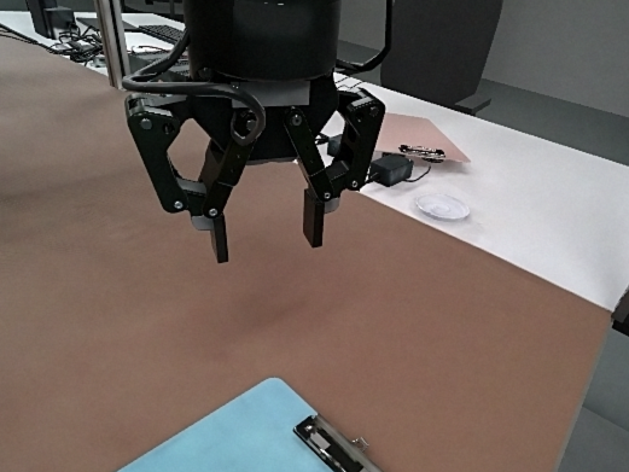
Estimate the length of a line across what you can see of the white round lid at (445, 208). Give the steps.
Real size ≈ 9.7 cm
Endpoints: (416, 202), (469, 213)
Size in the image = √((469 − 416)² + (213 − 202)²) = 54 px
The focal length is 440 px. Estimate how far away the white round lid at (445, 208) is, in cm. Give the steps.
Depth = focal length × real size ÷ size in the image = 440 × 9.7 ÷ 54 = 79.0 cm
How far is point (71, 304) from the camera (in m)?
0.486
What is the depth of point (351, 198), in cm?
79.2
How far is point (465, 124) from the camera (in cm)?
129.7
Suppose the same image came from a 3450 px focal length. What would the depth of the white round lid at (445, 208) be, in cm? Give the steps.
Depth = focal length × real size ÷ size in the image = 3450 × 9.7 ÷ 54 = 619.7 cm
